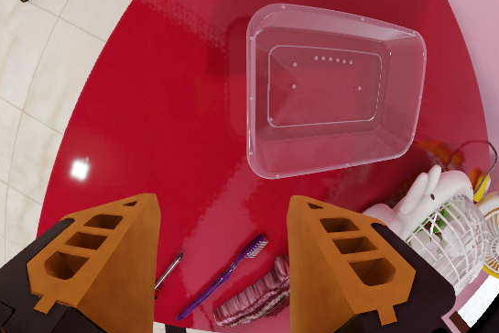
- closer to fingertips, the striped cloth seen at (271, 302) vs the purple toothbrush seen at (258, 242): The purple toothbrush
- the clear plastic container seen at (315, 100) L-R distance from jaws: Right 0.073 m
- side offset from the jaws to pixel (253, 266): Right 0.028 m
- fingertip approach offset of the clear plastic container seen at (315, 100): 0.122 m
